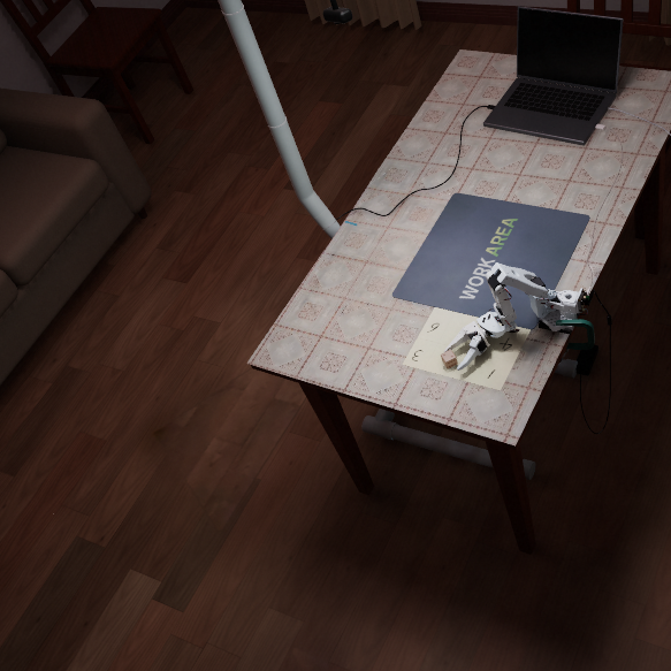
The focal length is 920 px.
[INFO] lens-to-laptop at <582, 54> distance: 2.63 m
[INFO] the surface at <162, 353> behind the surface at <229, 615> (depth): 0.79 m
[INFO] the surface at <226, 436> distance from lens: 3.21 m
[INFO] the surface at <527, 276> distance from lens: 2.10 m
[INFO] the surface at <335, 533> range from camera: 2.84 m
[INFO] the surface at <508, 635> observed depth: 2.49 m
